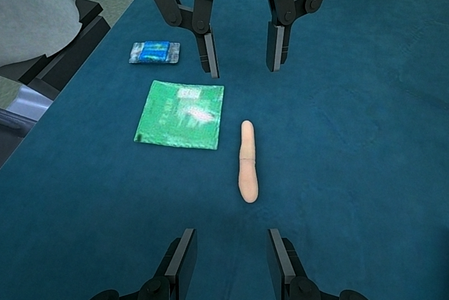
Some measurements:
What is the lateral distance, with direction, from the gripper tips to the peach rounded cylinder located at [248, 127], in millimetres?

right 17 mm

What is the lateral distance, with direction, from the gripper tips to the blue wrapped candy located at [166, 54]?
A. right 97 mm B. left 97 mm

B

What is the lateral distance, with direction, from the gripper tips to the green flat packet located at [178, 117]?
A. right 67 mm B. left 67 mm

B

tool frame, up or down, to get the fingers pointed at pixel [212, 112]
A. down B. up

B

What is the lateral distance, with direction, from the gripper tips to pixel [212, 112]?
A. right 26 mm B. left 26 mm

B

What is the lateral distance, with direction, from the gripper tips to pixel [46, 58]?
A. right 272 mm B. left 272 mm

B

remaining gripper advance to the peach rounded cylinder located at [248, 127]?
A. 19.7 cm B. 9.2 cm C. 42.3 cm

B

